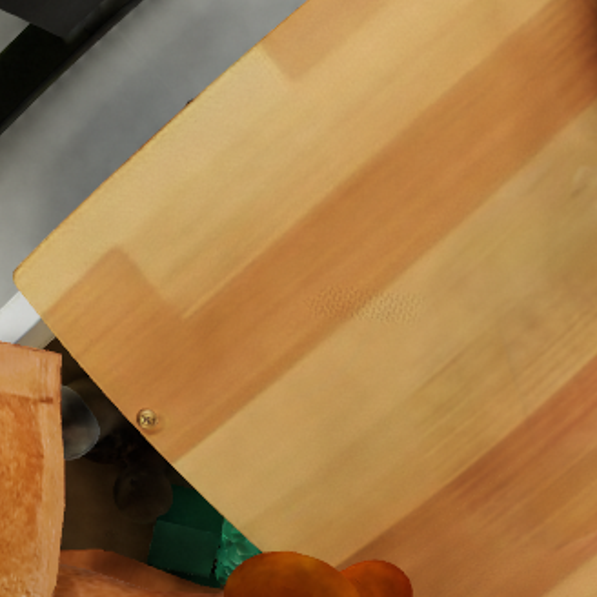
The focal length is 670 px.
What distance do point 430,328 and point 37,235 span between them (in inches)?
27.49

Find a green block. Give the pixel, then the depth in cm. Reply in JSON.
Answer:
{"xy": [175, 548], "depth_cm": 29.2}

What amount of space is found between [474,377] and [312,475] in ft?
0.19

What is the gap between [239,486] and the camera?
207 mm

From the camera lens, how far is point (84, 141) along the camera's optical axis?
0.76m

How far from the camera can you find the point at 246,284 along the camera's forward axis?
0.19m

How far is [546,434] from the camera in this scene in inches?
7.79

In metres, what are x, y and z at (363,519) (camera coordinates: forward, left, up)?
(0.207, -0.019, -0.071)

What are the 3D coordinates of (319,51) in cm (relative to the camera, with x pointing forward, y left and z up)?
(18.0, -0.5, 6.9)

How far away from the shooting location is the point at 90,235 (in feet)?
0.64

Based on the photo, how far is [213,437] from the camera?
0.669 ft

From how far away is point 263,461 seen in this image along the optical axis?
0.20m

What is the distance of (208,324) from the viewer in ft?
0.65

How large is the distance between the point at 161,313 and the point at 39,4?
54.0 centimetres
